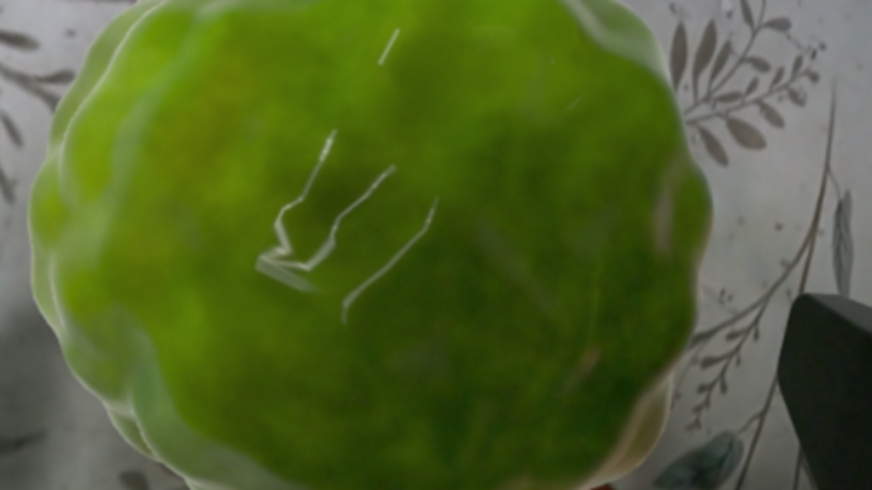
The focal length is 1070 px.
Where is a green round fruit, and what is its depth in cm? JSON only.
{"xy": [324, 231], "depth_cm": 9.1}
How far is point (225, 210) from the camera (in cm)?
9.2
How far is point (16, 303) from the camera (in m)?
0.147
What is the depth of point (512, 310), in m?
0.091
